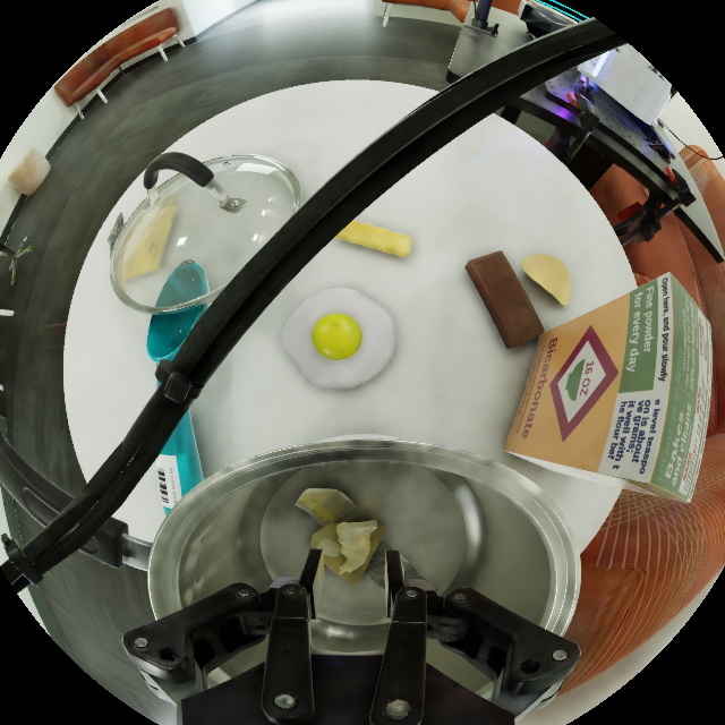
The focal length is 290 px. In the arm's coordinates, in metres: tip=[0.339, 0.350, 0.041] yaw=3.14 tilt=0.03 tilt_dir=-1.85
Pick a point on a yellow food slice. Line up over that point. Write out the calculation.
Yellow food slice: pixel (560, 280)
Going straight down, the gripper lands at: (355, 549)
Error right in the image ~ 0.161 m
Error up in the image ~ 0.178 m
Image right, in the arm's axes = (cos(yaw), sin(yaw)) = (cos(3.14), sin(3.14)) = (-1.000, 0.002)
Image up, in the arm's axes = (-sin(yaw), cos(yaw)) = (-0.002, -1.000)
Move = error right * image right + error up * image up = 0.161 * (-1.000, 0.002) + 0.178 * (-0.002, -1.000) = (-0.161, -0.178) m
Target = tip + move = (0.339, 0.350) + (-0.161, -0.178) = (0.178, 0.172) m
Length of the move = sqrt((-0.161)**2 + (-0.178)**2) = 0.240 m
Lined up before the move (within 0.02 m)? 0.240 >= 0.02, so no
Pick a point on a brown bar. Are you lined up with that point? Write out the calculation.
Brown bar: pixel (501, 299)
Going straight down, the gripper lands at: (355, 549)
Error right in the image ~ 0.100 m
Error up in the image ~ 0.156 m
Image right, in the arm's axes = (cos(yaw), sin(yaw)) = (cos(3.14), sin(3.14)) = (-1.000, 0.002)
Image up, in the arm's axes = (-sin(yaw), cos(yaw)) = (-0.002, -1.000)
Move = error right * image right + error up * image up = 0.100 * (-1.000, 0.002) + 0.156 * (-0.002, -1.000) = (-0.100, -0.156) m
Target = tip + move = (0.339, 0.350) + (-0.100, -0.156) = (0.239, 0.194) m
Length of the move = sqrt((-0.100)**2 + (-0.156)**2) = 0.185 m
Lined up (within 0.02 m)? 0.185 >= 0.02, so no
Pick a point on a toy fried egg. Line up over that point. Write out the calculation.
Toy fried egg: pixel (344, 355)
Going straight down, the gripper lands at: (355, 549)
Error right in the image ~ -0.005 m
Error up in the image ~ 0.118 m
Image right, in the arm's axes = (cos(yaw), sin(yaw)) = (cos(3.14), sin(3.14)) = (-1.000, 0.002)
Image up, in the arm's axes = (-sin(yaw), cos(yaw)) = (-0.002, -1.000)
Move = error right * image right + error up * image up = -0.005 * (-1.000, 0.002) + 0.118 * (-0.002, -1.000) = (0.005, -0.118) m
Target = tip + move = (0.339, 0.350) + (0.005, -0.118) = (0.344, 0.232) m
Length of the move = sqrt(0.005**2 + (-0.118)**2) = 0.118 m
Lined up before the move (within 0.02 m)? 0.118 >= 0.02, so no
